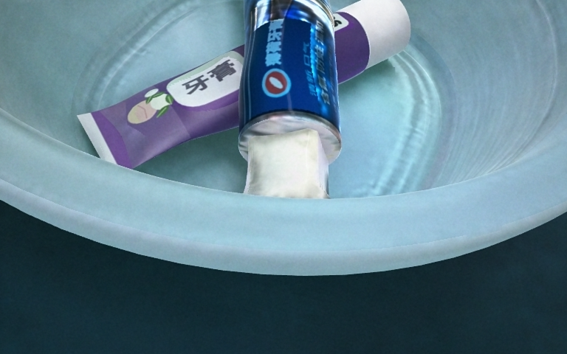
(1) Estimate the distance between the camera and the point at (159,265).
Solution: Approximately 17.1 centimeters
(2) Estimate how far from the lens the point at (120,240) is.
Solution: Approximately 7.8 centimeters
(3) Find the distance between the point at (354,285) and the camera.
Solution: Approximately 17.3 centimeters
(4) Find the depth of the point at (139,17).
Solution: Approximately 23.7 centimeters
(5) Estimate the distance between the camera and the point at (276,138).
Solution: Approximately 13.7 centimeters
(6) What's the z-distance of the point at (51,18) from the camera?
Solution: Approximately 19.3 centimeters
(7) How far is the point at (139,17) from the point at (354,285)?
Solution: Approximately 18.5 centimeters
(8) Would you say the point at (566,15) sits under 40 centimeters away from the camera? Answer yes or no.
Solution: Yes
